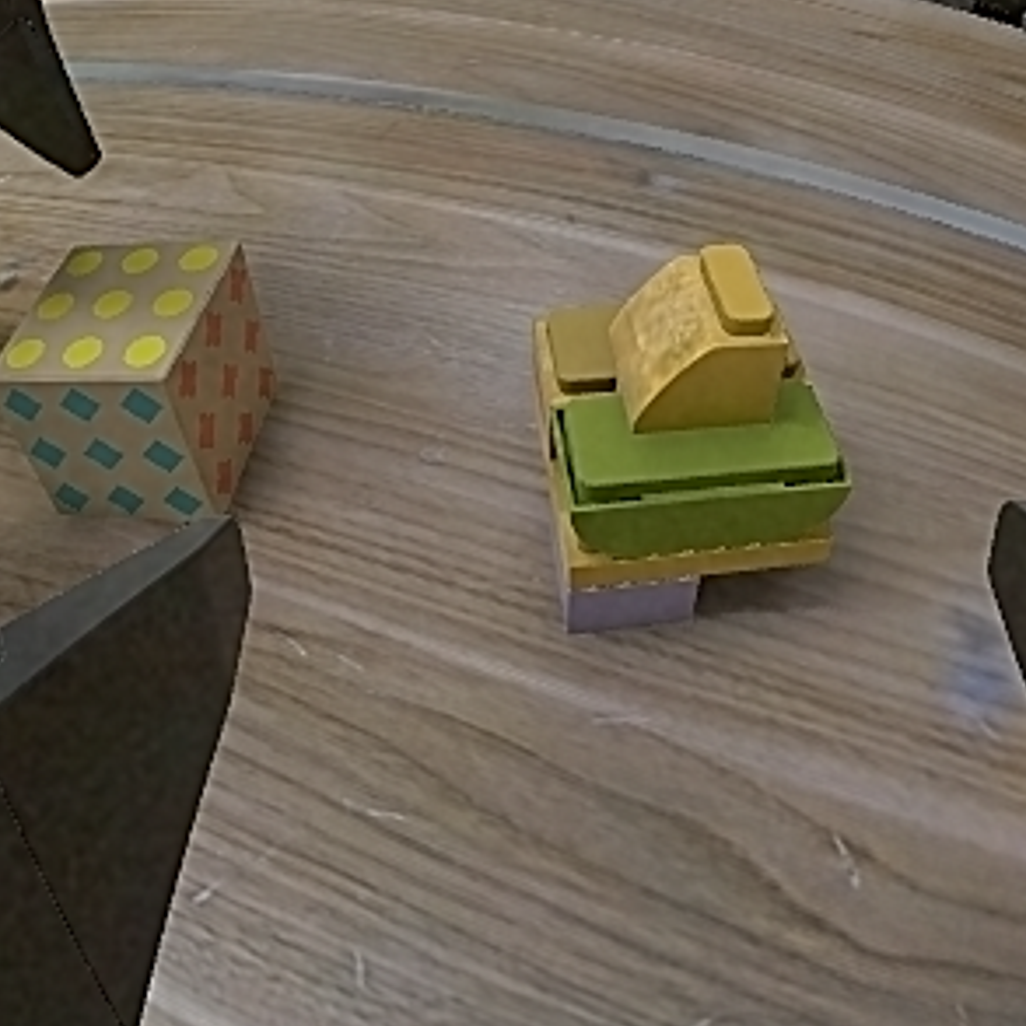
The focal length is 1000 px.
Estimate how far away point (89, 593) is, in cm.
8.2
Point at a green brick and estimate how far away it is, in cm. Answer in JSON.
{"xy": [775, 470], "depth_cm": 21.3}
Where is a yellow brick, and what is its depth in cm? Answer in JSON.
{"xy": [730, 334], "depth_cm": 20.0}
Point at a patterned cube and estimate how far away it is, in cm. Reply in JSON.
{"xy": [187, 362], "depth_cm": 23.1}
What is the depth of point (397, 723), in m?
0.237
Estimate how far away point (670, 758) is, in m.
0.234
